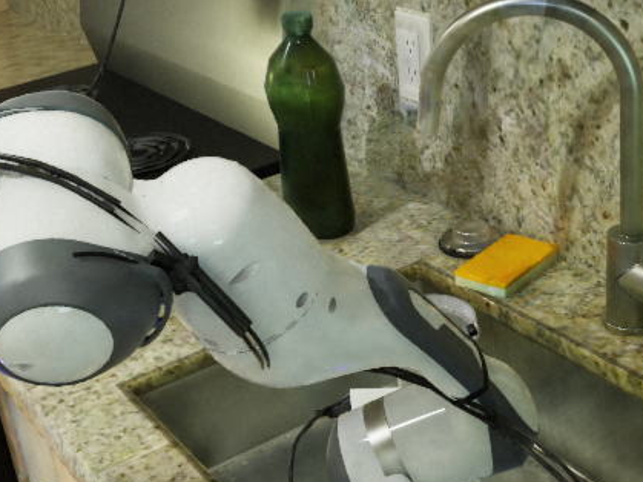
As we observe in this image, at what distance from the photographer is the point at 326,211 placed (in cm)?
138.8

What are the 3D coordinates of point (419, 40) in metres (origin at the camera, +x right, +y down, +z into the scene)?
(0.123, -0.252, 1.382)

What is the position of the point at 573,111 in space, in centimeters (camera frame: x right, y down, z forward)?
(27.4, -14.1, 120.2)

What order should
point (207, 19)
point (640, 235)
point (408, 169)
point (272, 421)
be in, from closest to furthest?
point (640, 235), point (272, 421), point (408, 169), point (207, 19)

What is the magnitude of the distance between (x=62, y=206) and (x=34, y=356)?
0.297 ft

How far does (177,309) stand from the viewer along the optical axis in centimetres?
71.3

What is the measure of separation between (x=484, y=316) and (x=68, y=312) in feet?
2.330

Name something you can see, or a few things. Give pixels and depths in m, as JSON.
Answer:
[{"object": "faucet spout", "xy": [636, 125], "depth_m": 1.054}, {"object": "orange sponge", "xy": [484, 269], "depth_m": 1.260}]

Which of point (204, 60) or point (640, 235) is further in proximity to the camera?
point (204, 60)

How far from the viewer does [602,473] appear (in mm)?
1157

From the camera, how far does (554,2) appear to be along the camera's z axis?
1.023 meters

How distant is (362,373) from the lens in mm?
1334

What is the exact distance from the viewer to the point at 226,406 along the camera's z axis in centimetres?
123.0

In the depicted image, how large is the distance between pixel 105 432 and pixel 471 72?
61.0 cm

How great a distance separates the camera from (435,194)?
4.829 ft

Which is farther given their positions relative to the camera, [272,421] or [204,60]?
[204,60]

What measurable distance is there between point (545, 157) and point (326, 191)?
0.277 m

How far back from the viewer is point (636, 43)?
1097mm
